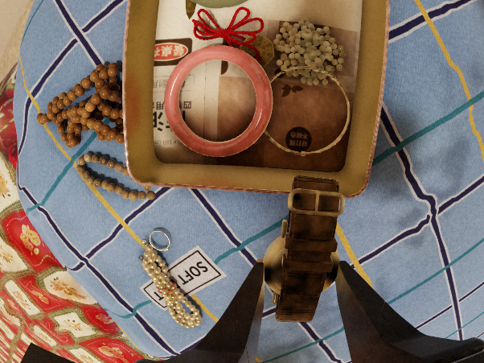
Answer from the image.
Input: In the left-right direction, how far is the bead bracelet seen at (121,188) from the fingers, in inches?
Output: left 5.6
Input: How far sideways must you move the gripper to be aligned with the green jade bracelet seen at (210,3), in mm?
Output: left 53
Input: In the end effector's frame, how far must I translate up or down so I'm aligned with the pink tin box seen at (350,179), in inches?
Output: up 0.7
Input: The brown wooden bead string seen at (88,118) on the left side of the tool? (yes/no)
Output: yes
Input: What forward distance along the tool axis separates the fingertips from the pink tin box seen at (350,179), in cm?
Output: 6.7
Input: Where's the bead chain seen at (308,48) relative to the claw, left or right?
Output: right
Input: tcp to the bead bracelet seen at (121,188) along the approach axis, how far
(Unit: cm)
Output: 8.2
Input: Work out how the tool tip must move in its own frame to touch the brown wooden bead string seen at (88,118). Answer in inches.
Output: left 6.0, then up 2.7, then forward 2.9
